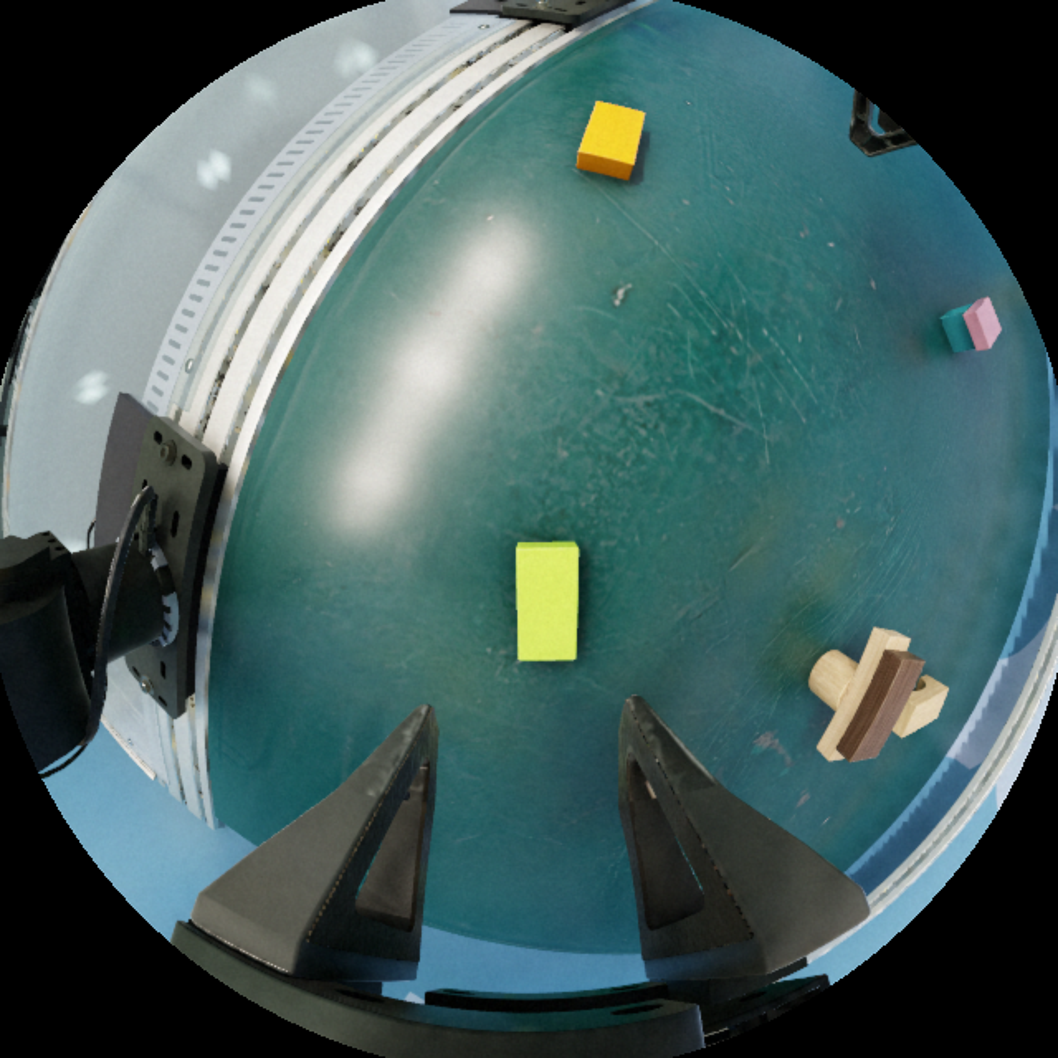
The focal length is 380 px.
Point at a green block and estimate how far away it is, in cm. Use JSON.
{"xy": [536, 567], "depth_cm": 14.7}
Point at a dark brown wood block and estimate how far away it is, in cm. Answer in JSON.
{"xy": [881, 700], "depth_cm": 10.9}
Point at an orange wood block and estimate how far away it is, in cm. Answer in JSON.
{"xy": [600, 151], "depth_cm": 11.7}
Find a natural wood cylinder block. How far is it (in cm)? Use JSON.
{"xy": [822, 678], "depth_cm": 15.5}
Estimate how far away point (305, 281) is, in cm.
14.7
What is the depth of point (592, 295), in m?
0.143
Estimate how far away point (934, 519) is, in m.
0.153
